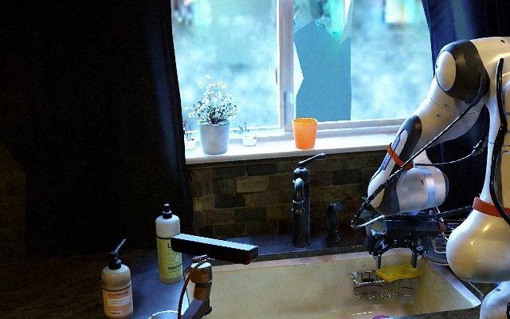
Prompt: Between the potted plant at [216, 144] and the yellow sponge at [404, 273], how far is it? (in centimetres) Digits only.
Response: 66

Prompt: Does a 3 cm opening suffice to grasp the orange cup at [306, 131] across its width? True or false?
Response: false

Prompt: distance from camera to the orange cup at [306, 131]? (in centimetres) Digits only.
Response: 188

